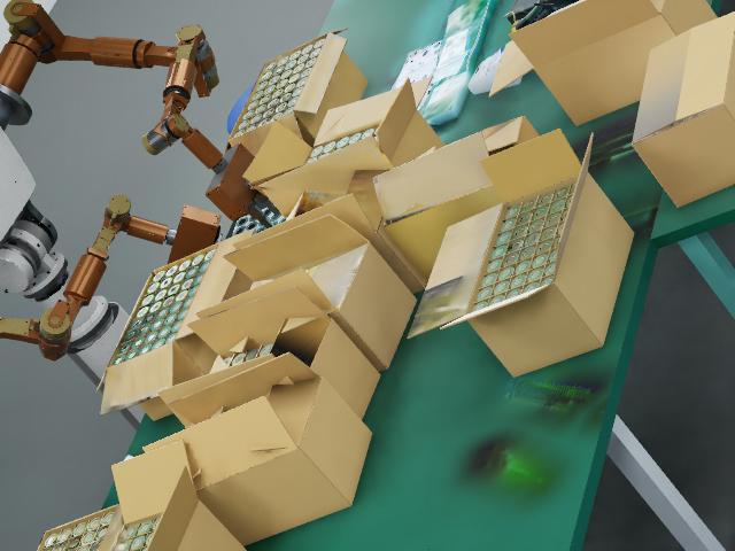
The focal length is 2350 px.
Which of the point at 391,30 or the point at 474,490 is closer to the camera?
the point at 474,490

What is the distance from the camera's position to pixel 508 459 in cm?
389.1

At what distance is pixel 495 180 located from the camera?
4.188 m

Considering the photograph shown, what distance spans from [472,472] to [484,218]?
0.522m

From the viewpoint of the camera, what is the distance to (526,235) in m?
4.092

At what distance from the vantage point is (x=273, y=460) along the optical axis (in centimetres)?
405.1

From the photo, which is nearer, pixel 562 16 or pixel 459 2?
pixel 562 16

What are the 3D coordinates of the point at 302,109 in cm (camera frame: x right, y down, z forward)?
(-14.1, -36.0, 509.2)

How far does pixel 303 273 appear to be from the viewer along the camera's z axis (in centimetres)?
428.4

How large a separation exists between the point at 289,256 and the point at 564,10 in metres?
0.701

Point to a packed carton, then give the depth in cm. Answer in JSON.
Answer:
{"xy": [586, 301], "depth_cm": 396.7}

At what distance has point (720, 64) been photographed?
13.421 feet

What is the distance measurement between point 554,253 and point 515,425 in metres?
0.301

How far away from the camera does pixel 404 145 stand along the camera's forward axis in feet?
15.339

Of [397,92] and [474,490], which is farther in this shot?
[397,92]

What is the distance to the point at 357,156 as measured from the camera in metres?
4.562

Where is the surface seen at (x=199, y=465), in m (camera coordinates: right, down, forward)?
(-0.296, 0.334, 4.124)

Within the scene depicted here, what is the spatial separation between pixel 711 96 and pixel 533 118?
29.96 inches
